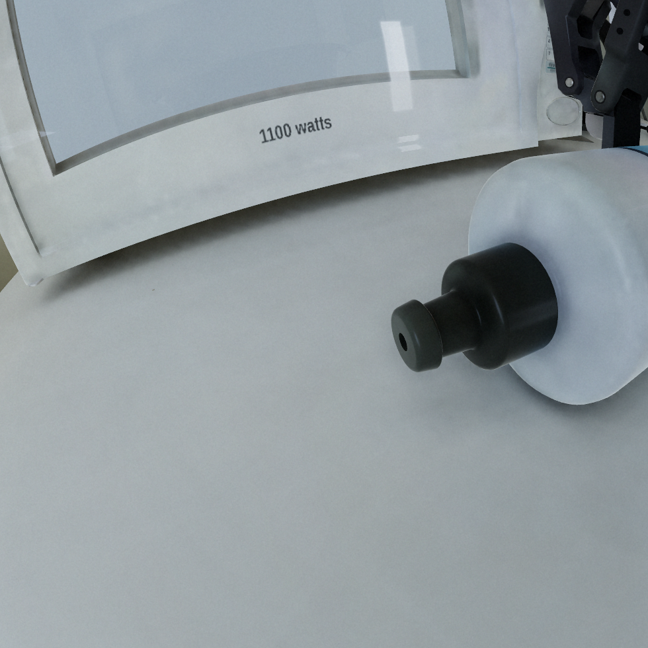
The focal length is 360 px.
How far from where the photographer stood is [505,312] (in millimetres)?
63

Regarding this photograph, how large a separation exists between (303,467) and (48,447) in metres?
0.094

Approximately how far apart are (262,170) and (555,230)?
17.9 cm

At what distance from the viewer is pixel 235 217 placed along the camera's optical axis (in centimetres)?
25.0

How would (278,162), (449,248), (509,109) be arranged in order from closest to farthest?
(449,248), (278,162), (509,109)

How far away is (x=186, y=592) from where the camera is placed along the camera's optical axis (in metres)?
0.060

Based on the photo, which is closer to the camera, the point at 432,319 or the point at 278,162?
the point at 432,319

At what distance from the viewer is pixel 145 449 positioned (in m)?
0.095

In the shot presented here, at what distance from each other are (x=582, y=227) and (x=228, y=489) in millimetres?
98

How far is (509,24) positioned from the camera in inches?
7.40

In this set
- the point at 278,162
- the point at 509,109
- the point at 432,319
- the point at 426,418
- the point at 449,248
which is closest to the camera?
the point at 432,319

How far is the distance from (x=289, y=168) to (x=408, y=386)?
16.0 centimetres

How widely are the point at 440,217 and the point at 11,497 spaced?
23.5cm

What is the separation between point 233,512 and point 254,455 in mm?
17

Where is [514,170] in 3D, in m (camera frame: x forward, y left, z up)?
(0.069, -0.043, 0.034)

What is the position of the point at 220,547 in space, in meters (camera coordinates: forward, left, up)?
(0.070, 0.023, -0.051)

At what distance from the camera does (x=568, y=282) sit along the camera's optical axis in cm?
6.2

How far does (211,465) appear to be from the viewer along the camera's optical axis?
0.089 meters

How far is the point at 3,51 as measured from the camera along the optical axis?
0.351ft

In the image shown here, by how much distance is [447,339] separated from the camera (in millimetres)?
69

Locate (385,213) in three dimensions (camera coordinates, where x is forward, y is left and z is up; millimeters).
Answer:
(206, -37, 65)

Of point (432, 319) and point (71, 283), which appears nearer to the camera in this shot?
point (432, 319)

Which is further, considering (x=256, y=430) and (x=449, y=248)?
(x=449, y=248)
